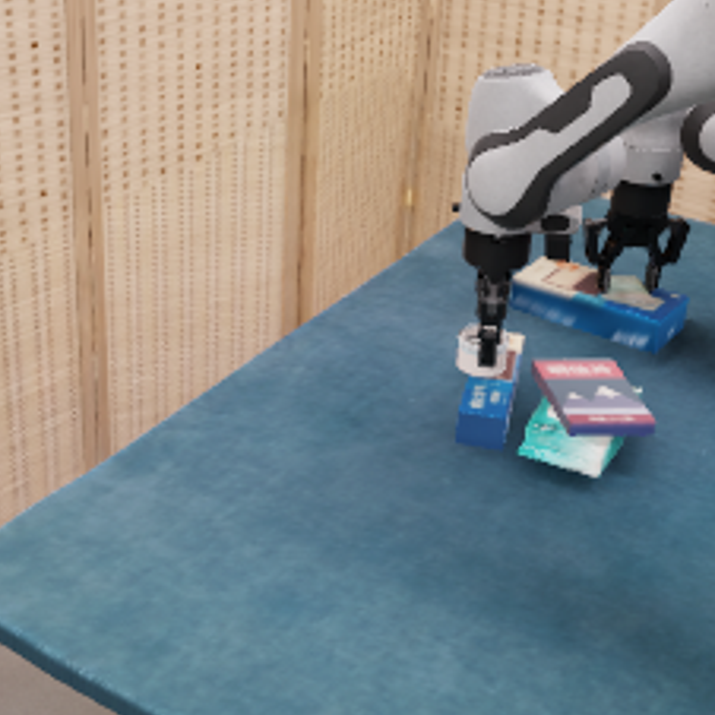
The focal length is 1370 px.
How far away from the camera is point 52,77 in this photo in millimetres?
1995

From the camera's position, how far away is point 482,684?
1.279m

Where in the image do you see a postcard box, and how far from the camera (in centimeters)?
(605, 409), 159.5 centimeters

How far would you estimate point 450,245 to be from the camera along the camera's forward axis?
2.133m

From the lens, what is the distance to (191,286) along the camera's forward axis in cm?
242.1

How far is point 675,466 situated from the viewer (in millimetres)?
1623

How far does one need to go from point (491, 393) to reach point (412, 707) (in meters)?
0.499

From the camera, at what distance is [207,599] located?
1352mm

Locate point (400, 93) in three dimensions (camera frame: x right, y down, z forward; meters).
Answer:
(0.084, -0.530, 2.756)

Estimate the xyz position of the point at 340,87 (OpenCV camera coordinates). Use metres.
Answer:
(-0.034, -0.504, 2.546)

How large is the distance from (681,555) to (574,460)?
6.42 inches

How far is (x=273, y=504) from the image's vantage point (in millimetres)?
1501

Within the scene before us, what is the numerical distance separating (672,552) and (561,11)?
138.8 centimetres

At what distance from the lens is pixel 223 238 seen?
244.5 cm
